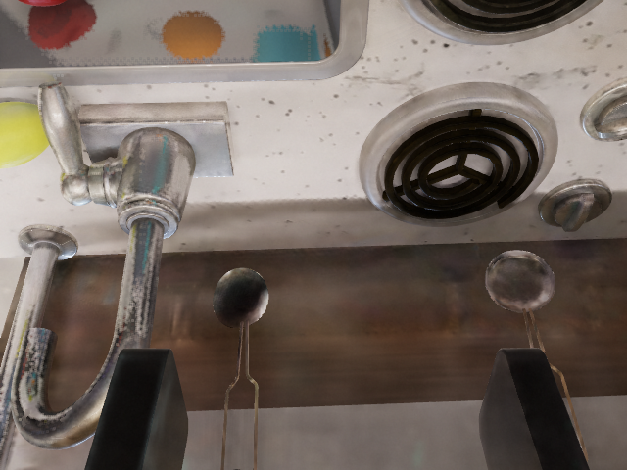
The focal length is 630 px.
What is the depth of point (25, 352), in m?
0.358
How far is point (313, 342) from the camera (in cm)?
47.1
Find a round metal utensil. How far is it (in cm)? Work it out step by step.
Pixel: (512, 275)
Opposite edges: (512, 312), (554, 278)
Apparent size = sqrt((554 - 512)**2 + (312 - 278)**2) = 54 px
Physical size ~ 3.7 cm
Distance from the camera = focal length * physical size / apparent size = 630 * 3.7 / 54 = 43.2 cm
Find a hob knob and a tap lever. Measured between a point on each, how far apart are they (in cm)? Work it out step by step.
Hob knob: at (578, 204), depth ~ 47.0 cm
Tap lever: at (74, 190), depth ~ 37.4 cm
Gap in the image plane ~ 33.9 cm
Depth gap = 47.0 - 37.4 = 9.6 cm
Distance = sqrt(gap in the image plane**2 + depth gap**2) = sqrt(33.9**2 + 9.6**2) = 35.2 cm
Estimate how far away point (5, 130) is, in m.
0.368
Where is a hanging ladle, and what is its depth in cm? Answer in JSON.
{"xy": [245, 306], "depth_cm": 42.4}
